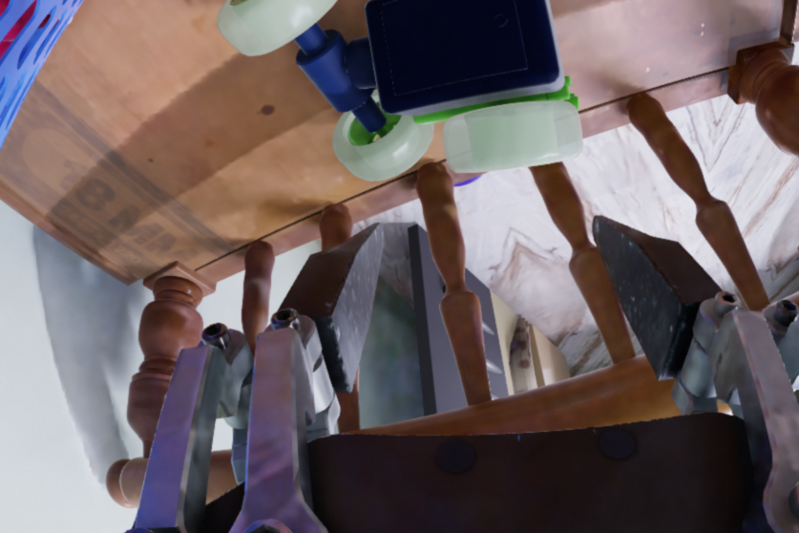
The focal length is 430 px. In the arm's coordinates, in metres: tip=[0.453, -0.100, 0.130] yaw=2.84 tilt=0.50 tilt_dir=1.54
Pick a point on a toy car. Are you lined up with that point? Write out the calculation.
Toy car: at (444, 55)
Where the gripper would land: (435, 50)
Offset right in the picture ≈ 0.003 m
Offset up in the picture ≈ -0.002 m
Picture right, in the arm's axes = (cos(yaw), sin(yaw)) = (cos(2.84), sin(2.84)) = (-0.955, 0.297)
Picture up, in the arm's axes = (-sin(yaw), cos(yaw)) = (-0.297, -0.955)
Move = offset right × picture right + offset up × picture up = 0.003 × (-0.955, 0.297) + (-0.002) × (-0.297, -0.955) = (-0.002, 0.003) m
Target = tip + move = (0.453, -0.100) + (-0.002, 0.003) = (0.451, -0.097) m
Distance to move = √((-0.002)² + 0.003²) = 0.004 m
Lined up (within 0.02 m)? 0.004 < 0.02, so yes
